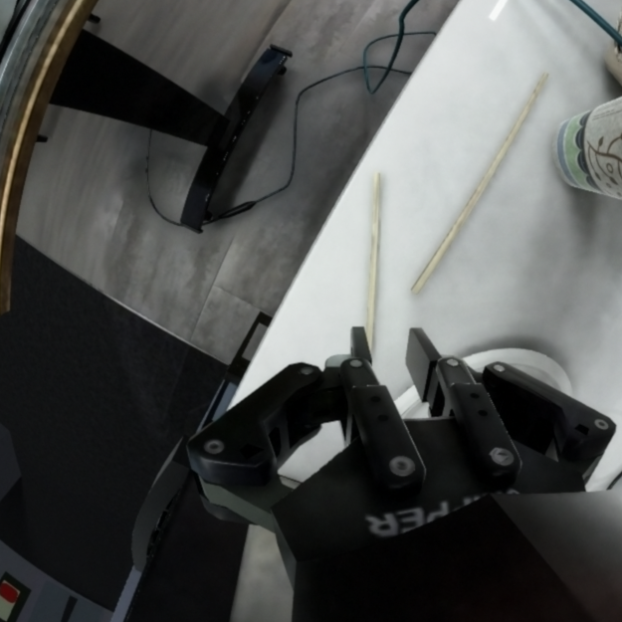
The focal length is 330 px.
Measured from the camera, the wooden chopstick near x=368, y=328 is twenty-five centimetres away.
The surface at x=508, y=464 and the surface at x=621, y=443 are forty-nine centimetres apart.
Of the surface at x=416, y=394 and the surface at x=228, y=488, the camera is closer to the surface at x=228, y=488.
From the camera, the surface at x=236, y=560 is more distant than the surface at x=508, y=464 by fifteen centimetres.
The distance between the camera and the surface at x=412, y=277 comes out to twenty-four centimetres.
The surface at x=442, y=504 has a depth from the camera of six centimetres.
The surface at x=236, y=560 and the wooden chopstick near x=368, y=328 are twenty-two centimetres apart.
